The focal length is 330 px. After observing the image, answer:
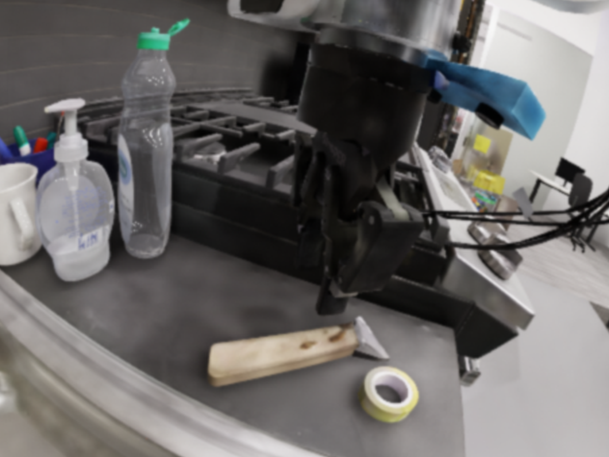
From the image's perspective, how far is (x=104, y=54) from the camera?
434 mm

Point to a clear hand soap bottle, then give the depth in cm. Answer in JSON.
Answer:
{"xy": [60, 225], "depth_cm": 22.2}

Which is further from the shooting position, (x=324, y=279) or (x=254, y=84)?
(x=254, y=84)

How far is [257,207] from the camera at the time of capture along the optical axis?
0.333 meters

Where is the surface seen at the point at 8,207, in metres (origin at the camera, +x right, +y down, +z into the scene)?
(-0.281, -0.025, 0.221)

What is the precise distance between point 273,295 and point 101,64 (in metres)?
0.486

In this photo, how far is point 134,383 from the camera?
0.606 ft

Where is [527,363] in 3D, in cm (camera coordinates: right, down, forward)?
(133.4, 77.8, 151.6)

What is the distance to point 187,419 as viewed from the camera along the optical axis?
173 mm

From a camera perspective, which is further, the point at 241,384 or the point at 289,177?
the point at 289,177

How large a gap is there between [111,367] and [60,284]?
0.122m

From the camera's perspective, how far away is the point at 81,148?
0.722 ft

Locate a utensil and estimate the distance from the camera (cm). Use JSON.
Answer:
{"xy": [281, 357], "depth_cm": 23.1}

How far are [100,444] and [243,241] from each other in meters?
0.259

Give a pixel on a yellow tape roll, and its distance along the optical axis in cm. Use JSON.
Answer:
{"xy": [370, 395], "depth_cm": 21.3}

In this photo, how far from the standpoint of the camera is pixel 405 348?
0.285 metres

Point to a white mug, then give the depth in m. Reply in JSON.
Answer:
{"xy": [8, 204], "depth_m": 0.218}

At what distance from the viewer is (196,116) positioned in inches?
21.20

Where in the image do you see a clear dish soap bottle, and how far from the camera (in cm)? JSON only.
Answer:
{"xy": [155, 138], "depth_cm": 26.3}

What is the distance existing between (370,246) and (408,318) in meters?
0.209

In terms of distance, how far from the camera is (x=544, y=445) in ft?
3.272

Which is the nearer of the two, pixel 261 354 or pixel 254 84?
pixel 261 354
